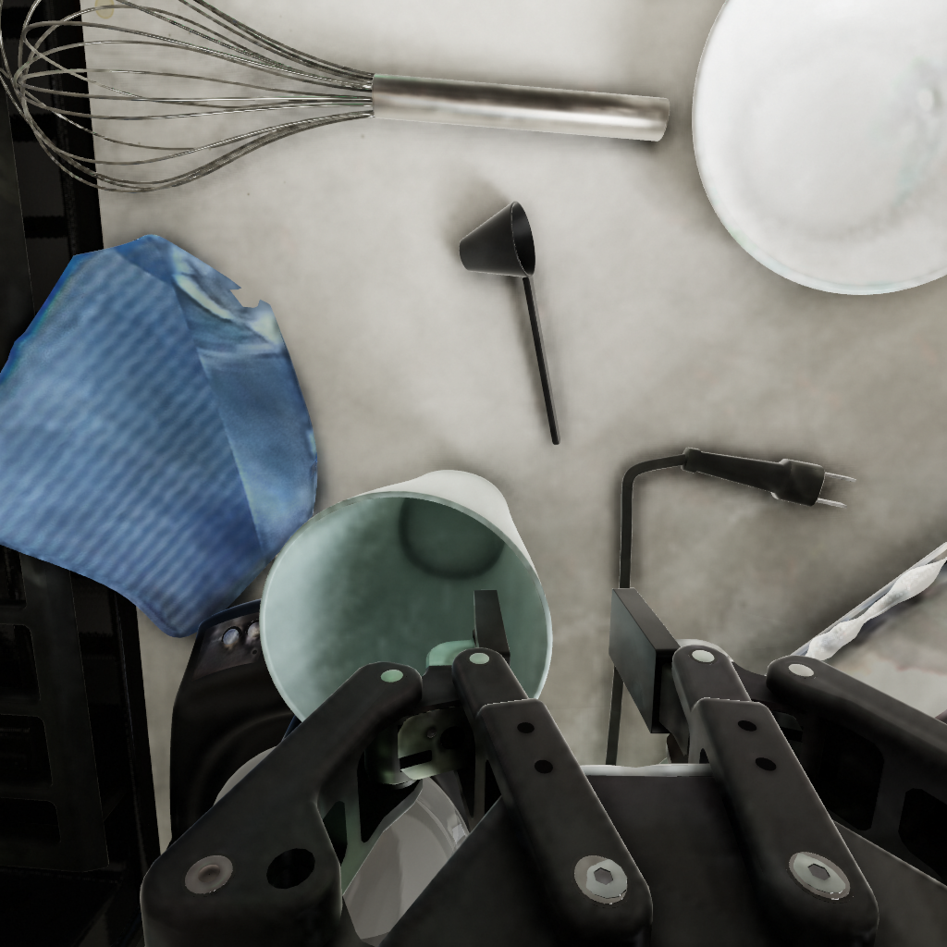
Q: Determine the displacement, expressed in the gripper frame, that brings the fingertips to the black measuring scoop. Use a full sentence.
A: For the tool tip to get to the black measuring scoop, move it 0.9 centimeters left, 12.5 centimeters up and 9.9 centimeters forward.
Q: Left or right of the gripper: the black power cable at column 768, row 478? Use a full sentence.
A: To grasp the black power cable at column 768, row 478, the jaws have to slide right.
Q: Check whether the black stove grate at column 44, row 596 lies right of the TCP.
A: No.
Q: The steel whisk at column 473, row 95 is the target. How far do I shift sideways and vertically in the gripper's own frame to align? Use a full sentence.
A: In the gripper's frame, pointing the fingers straight at the steel whisk at column 473, row 95 calls for a shift of 2.0 centimeters left and 18.3 centimeters up.
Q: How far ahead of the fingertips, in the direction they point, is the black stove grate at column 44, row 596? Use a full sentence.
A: The remaining forward travel before the fingers are even with the black stove grate at column 44, row 596 is 11.5 centimeters.
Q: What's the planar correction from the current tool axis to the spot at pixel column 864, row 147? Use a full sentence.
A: Aligning the claw with the spot at pixel column 864, row 147 in the tool frame takes 14.7 centimeters right and 16.5 centimeters up.
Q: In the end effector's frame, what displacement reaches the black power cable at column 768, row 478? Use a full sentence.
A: Using the gripper's own axes, the move from the fingertips to the black power cable at column 768, row 478 is 11.7 centimeters right, 2.2 centimeters up and 9.5 centimeters forward.
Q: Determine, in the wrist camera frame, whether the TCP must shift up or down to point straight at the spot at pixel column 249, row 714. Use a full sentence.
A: Seen from the hand camera, aiming at the spot at pixel column 249, row 714 calls for a shift down.
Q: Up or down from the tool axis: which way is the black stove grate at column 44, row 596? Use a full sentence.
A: In the end effector's frame, pointing straight at the black stove grate at column 44, row 596 requires the gripper to move down.
